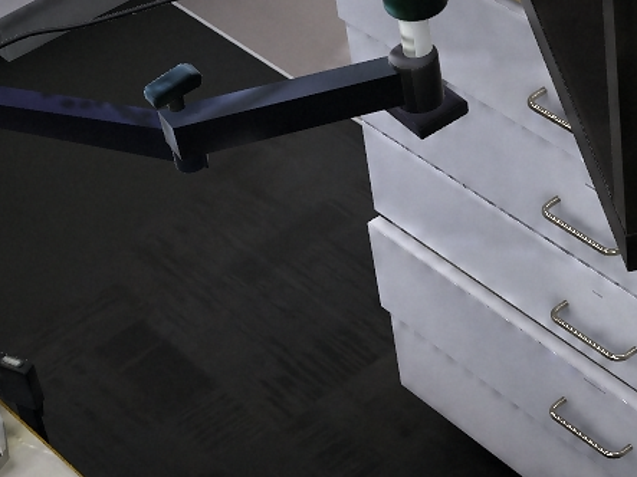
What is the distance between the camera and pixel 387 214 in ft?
7.647

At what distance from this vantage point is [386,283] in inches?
94.34

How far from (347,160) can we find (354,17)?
95.3 centimetres

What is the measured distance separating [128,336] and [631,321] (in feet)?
3.328

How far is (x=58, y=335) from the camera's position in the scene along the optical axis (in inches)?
112.58

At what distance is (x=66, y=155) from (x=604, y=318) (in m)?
1.351

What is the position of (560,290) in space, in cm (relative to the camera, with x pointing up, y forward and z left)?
(-5.5, 209.6, -25.3)

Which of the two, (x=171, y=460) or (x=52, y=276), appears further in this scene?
(x=52, y=276)

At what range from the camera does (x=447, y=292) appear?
2.276 meters

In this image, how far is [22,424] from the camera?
154.1cm

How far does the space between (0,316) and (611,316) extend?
1.154m

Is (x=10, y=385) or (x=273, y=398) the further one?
(x=273, y=398)

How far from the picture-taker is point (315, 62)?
3.295 m

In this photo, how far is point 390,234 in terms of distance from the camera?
2331 mm

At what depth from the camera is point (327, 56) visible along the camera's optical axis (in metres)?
3.303

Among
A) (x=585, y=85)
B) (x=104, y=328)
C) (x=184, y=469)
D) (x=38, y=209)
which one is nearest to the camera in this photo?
(x=585, y=85)

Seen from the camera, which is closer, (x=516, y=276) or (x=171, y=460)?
(x=516, y=276)

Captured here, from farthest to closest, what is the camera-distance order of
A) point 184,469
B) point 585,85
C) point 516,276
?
1. point 184,469
2. point 516,276
3. point 585,85

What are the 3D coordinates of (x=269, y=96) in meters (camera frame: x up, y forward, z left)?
(0.076, 1.078, 0.026)

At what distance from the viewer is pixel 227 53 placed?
10.990 feet

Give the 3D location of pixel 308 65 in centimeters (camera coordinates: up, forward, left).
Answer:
(28.5, 329.1, 1.7)

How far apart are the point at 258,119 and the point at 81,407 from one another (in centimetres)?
171.4

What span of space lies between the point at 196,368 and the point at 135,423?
123 millimetres
